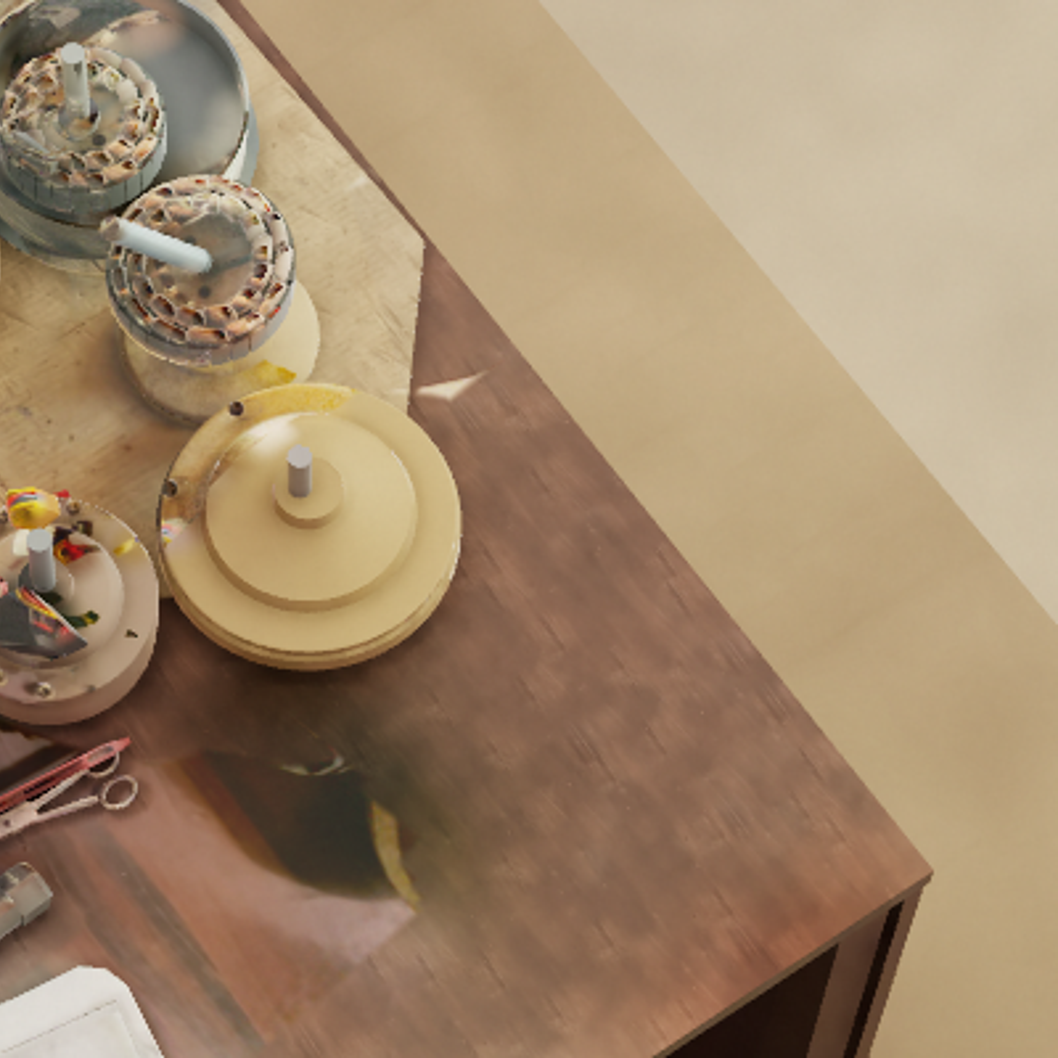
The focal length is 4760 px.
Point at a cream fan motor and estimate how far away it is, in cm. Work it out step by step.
Position in the image: (339, 503)
Edge pixels: (156, 526), (459, 526)
Apparent span = 459 - 156 = 303 px
Physical span ≈ 19.8 cm
Distance from the camera = focal length × physical span / apparent span = 4760 × 19.8 / 303 = 311.0 cm
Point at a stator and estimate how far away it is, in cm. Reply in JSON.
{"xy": [96, 157], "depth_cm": 318.1}
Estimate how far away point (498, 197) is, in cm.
413.7
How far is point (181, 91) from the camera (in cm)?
325.2
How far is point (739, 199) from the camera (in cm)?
413.3
